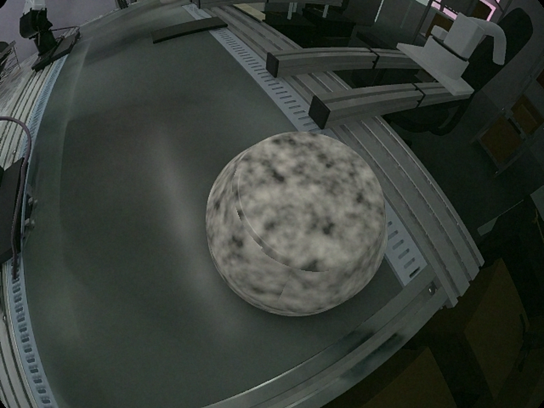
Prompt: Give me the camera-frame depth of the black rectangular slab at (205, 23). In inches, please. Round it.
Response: 15 inches

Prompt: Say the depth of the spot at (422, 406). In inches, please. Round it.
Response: 12 inches

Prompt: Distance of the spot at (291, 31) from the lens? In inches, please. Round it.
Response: 49 inches

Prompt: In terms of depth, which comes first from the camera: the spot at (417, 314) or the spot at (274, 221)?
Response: the spot at (274, 221)

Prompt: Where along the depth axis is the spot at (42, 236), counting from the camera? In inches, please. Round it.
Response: 6 inches

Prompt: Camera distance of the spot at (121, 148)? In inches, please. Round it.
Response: 8 inches

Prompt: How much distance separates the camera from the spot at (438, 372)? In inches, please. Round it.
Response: 13 inches

